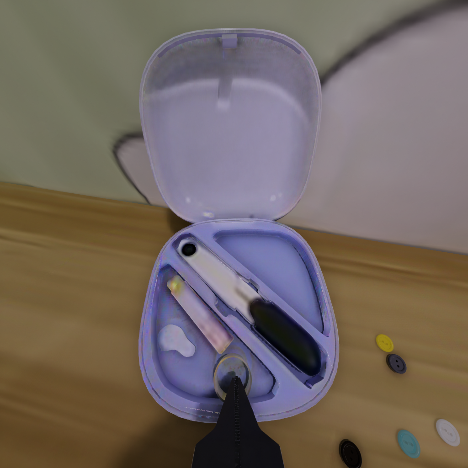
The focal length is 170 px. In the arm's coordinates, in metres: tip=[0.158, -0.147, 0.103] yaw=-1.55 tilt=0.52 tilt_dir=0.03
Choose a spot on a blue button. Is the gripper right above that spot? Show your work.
Blue button: pixel (410, 450)
Where the gripper would land: (235, 372)
Error right in the image ~ 0.104 m
Error up in the image ~ -0.041 m
Image right, in the arm's axes = (cos(yaw), sin(yaw)) = (cos(-1.55), sin(-1.55)) = (0.021, -1.000)
Image up, in the arm's axes = (-sin(yaw), cos(yaw)) = (1.000, 0.021)
Move = error right * image right + error up * image up = 0.104 * (0.021, -1.000) + (-0.041) * (1.000, 0.021) = (-0.039, -0.105) m
New position = tip + move = (0.158, -0.147) + (-0.039, -0.105) = (0.119, -0.252) m
Distance to move = sqrt((-0.039)**2 + (-0.105)**2) = 0.112 m
Lined up (within 0.02 m)? 0.112 >= 0.02, so no
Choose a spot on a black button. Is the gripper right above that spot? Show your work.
Black button: pixel (356, 459)
Where the gripper would land: (235, 372)
Error right in the image ~ 0.071 m
Error up in the image ~ -0.044 m
Image right, in the arm's axes = (cos(yaw), sin(yaw)) = (cos(-1.55), sin(-1.55)) = (0.021, -1.000)
Image up, in the arm's axes = (-sin(yaw), cos(yaw)) = (1.000, 0.021)
Move = error right * image right + error up * image up = 0.071 * (0.021, -1.000) + (-0.044) * (1.000, 0.021) = (-0.043, -0.072) m
New position = tip + move = (0.158, -0.147) + (-0.043, -0.072) = (0.115, -0.219) m
Distance to move = sqrt((-0.043)**2 + (-0.072)**2) = 0.084 m
Lined up (within 0.02 m)? 0.084 >= 0.02, so no
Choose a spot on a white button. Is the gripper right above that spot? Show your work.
White button: pixel (449, 437)
Where the gripper would land: (235, 372)
Error right in the image ~ 0.131 m
Error up in the image ~ -0.037 m
Image right, in the arm's axes = (cos(yaw), sin(yaw)) = (cos(-1.55), sin(-1.55)) = (0.021, -1.000)
Image up, in the arm's axes = (-sin(yaw), cos(yaw)) = (1.000, 0.021)
Move = error right * image right + error up * image up = 0.131 * (0.021, -1.000) + (-0.037) * (1.000, 0.021) = (-0.034, -0.132) m
New position = tip + move = (0.158, -0.147) + (-0.034, -0.132) = (0.124, -0.279) m
Distance to move = sqrt((-0.034)**2 + (-0.132)**2) = 0.136 m
Lined up (within 0.02 m)? 0.136 >= 0.02, so no
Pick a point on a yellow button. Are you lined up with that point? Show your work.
Yellow button: pixel (380, 337)
Where the gripper would land: (235, 372)
Error right in the image ~ 0.111 m
Error up in the image ~ 0.016 m
Image right, in the arm's axes = (cos(yaw), sin(yaw)) = (cos(-1.55), sin(-1.55)) = (0.021, -1.000)
Image up, in the arm's axes = (-sin(yaw), cos(yaw)) = (1.000, 0.021)
Move = error right * image right + error up * image up = 0.111 * (0.021, -1.000) + 0.016 * (1.000, 0.021) = (0.018, -0.111) m
New position = tip + move = (0.158, -0.147) + (0.018, -0.111) = (0.176, -0.258) m
Distance to move = sqrt(0.018**2 + (-0.111)**2) = 0.112 m
Lined up (within 0.02 m)? 0.112 >= 0.02, so no
